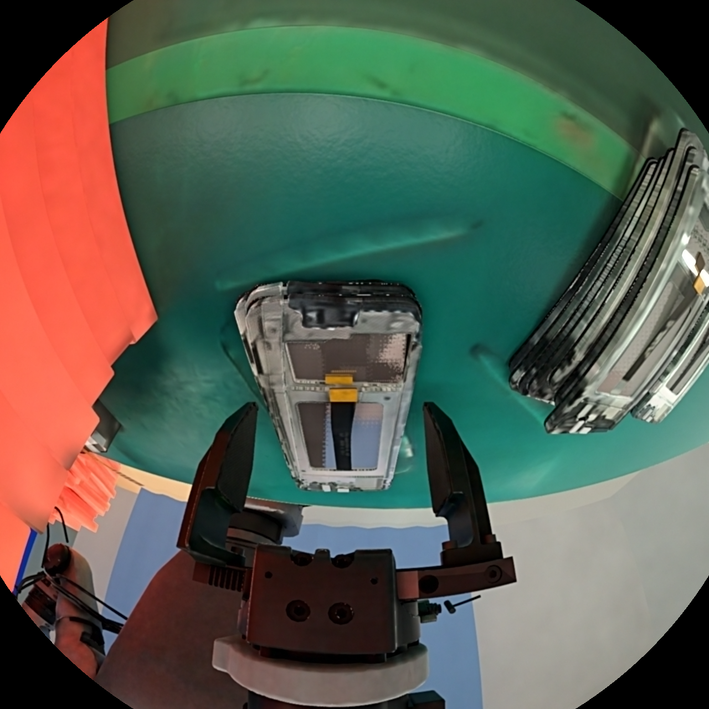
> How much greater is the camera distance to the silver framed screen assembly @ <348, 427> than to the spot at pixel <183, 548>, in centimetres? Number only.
7.7
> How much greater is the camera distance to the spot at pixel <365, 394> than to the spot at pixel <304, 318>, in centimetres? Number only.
2.8
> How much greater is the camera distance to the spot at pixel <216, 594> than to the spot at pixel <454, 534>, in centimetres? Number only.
9.8
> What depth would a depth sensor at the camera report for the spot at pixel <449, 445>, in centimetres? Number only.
10.3
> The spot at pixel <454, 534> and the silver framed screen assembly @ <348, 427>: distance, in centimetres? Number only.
7.9
